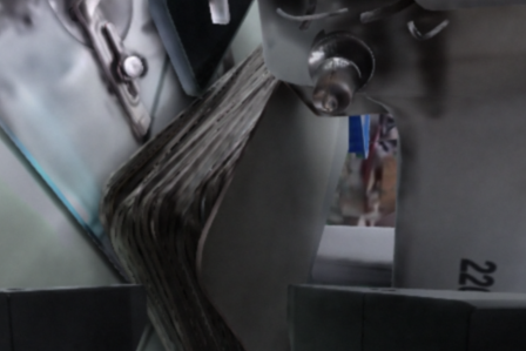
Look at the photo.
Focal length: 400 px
Along its own axes, the gripper should go toward the silver edge guide at <126, 72> by 54mm to the left and 75mm up.
The z-distance from the camera to the grey brown rectangular sheets at <284, 206> is 205mm.
The approach-axis offset between the TCP and the silver edge guide at <126, 72> is 108mm.
The gap from the gripper tips to the point at <424, 179> is around 105mm.
Compared with the jaws, the grey brown rectangular sheets at <284, 206> are off to the right.
